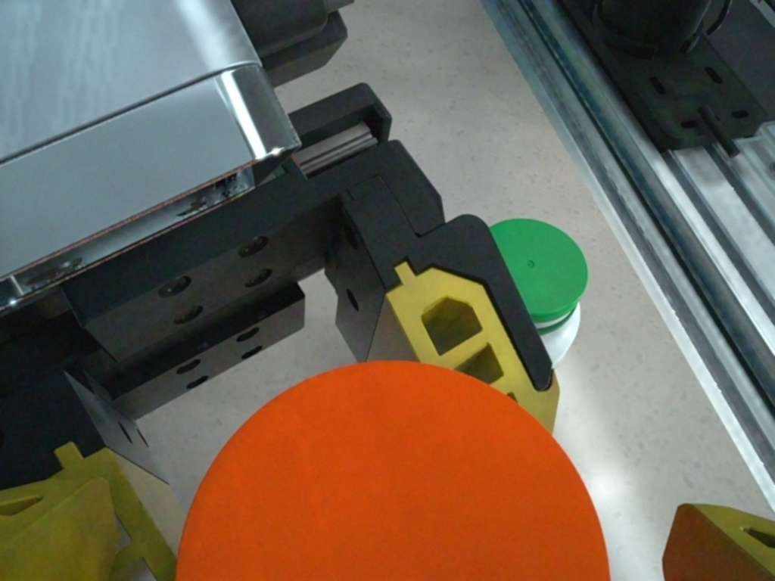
Input: sideways + vertical offset from gripper axis to the spot at [396, 324]
Output: 0.1 centimeters to the right / 1.0 centimeters up
Input: Looking at the image, does the spot at [299, 355] sit to the right of the end effector?
Options: Yes | No
Output: No
Input: How far is the fingertip position from the spot at [669, 60]?
Options: 21.0 centimeters | 5.3 centimeters | 41.8 centimeters | 10.5 centimeters
Output: 41.8 centimeters
Input: Along the direction of approach, how far does the spot at [299, 355] lie ahead of the tips?
Options: 19.9 centimeters | 34.8 centimeters | 61.0 centimeters
Output: 19.9 centimeters
Input: How far in front of the end effector tip, along its axis, is the spot at [396, 324]?
Options: 4.1 centimeters | 2.8 centimeters
Output: 4.1 centimeters
